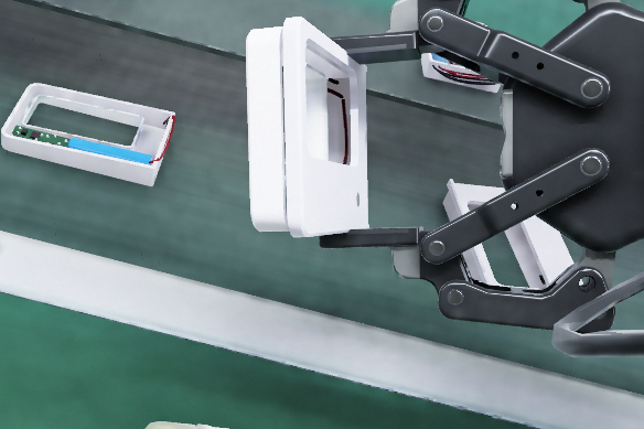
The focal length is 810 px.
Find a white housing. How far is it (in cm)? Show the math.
Location: (52, 148)
Opposite edges: (12, 111), (166, 150)
Size in pixels = sqrt((166 - 12)^2 + (150 - 111)^2) = 159 px
Actual size ≈ 10.0 cm
Depth = focal length * actual size / size in pixels = 810 * 10.0 / 159 = 50.9 cm
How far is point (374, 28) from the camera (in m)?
0.688
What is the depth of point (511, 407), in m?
0.427
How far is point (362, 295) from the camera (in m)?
0.472
